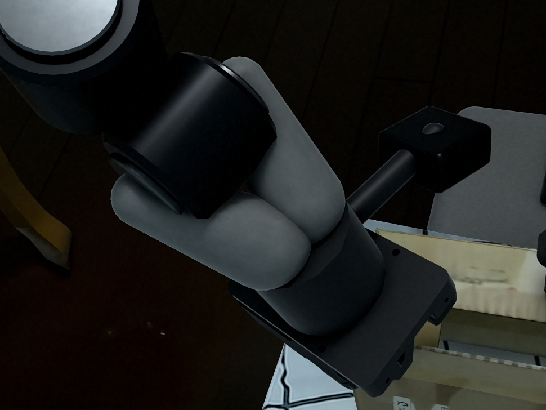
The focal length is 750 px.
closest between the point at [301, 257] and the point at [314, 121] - The point at [301, 257]
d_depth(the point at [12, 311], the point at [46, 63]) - 3.8 feet
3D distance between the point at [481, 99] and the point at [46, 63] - 4.4 feet
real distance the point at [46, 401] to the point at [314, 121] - 2.4 feet
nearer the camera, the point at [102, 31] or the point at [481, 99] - The point at [102, 31]
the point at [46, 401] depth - 4.3 feet
